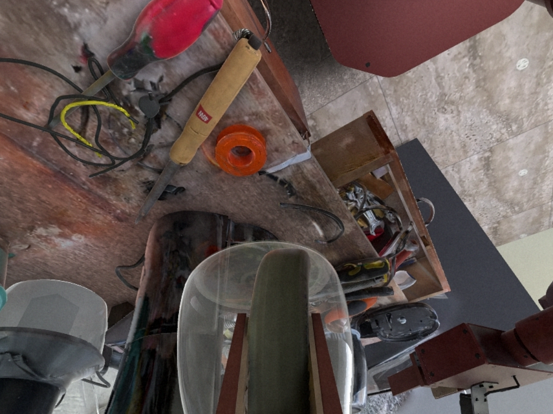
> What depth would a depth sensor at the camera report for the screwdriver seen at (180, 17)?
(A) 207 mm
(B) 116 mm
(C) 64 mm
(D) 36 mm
(A) 207 mm
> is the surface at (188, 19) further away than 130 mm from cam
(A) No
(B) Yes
(B) Yes
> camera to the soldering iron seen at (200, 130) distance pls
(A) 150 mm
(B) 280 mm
(B) 280 mm
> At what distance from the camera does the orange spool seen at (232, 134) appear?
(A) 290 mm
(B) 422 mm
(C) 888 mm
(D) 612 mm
(A) 290 mm
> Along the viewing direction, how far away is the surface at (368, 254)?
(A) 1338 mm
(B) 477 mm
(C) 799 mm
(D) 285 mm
(B) 477 mm
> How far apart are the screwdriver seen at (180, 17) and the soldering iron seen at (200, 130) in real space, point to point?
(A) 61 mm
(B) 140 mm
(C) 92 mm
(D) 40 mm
(C) 92 mm
